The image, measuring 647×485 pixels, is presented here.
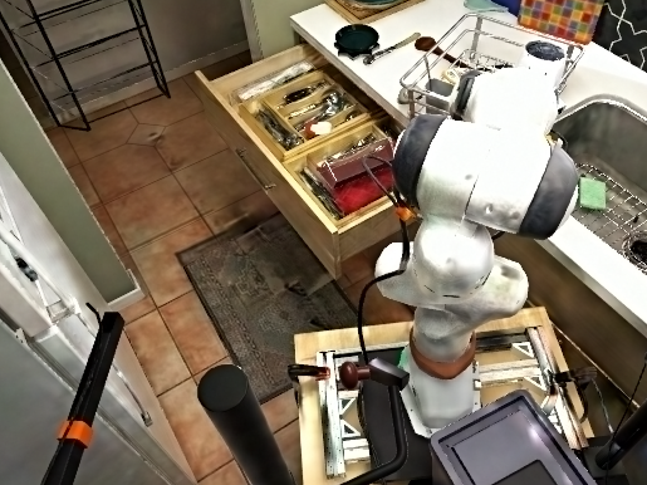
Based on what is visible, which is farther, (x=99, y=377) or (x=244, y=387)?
(x=99, y=377)

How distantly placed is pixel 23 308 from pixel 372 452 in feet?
2.226

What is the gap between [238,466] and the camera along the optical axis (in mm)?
1893

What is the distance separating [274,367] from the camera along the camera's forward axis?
209.7 cm

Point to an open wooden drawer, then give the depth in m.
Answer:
[283,196], 1.563 m

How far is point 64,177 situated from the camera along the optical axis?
180.2cm

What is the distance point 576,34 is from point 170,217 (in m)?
1.788

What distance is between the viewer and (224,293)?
2316mm

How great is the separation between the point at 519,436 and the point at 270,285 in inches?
58.68

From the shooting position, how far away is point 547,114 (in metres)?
0.673

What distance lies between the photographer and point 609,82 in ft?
5.055

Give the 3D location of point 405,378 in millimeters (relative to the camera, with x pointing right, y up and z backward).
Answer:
(104, -173, -722)

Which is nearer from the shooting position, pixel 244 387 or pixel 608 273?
pixel 244 387

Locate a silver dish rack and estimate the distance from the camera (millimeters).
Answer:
(475, 42), 1610 millimeters

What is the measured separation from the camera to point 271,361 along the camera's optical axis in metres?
2.113

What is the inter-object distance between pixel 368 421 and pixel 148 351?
1.266 metres

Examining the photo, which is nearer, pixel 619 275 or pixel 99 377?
pixel 99 377

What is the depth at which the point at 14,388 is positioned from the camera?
102.8cm

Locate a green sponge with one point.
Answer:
(597,196)

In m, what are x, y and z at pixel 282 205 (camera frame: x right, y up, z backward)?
(-0.117, 0.105, -1.616)
